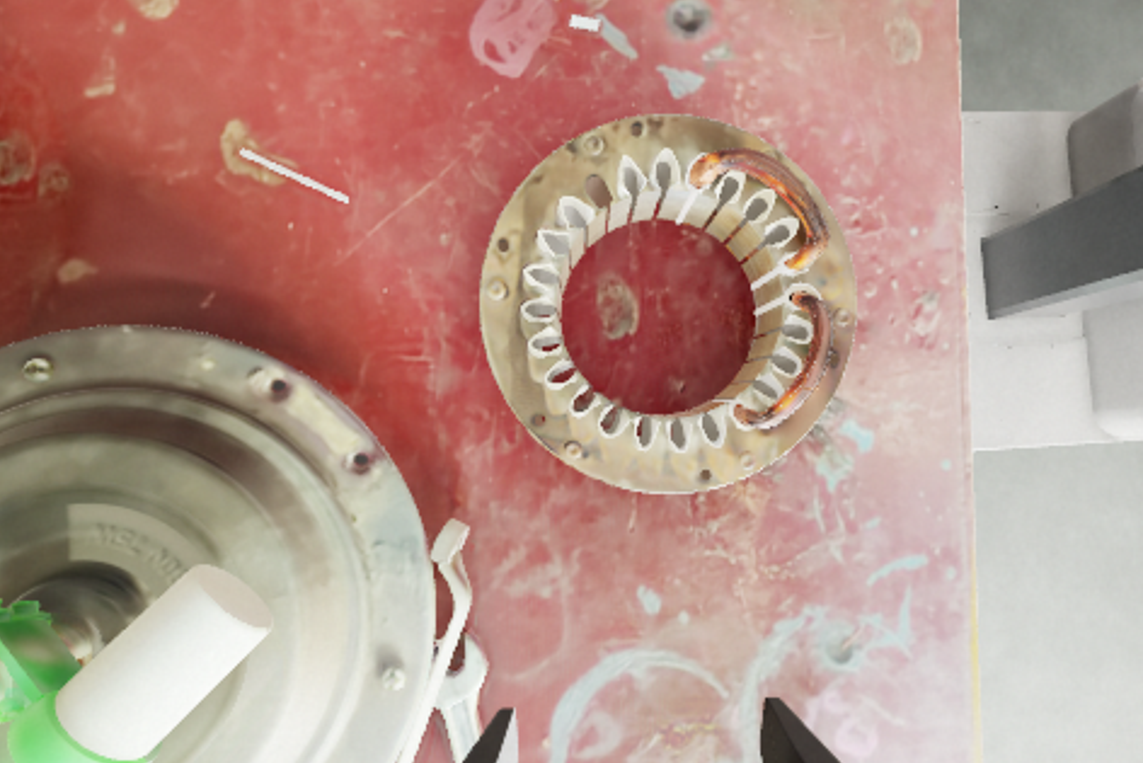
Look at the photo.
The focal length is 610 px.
Of the fan motor located at column 59, row 698 and the brown motor stator, which lies nearer to the camera? fan motor
What is the width of the brown motor stator? (in m) Number only. 0.144
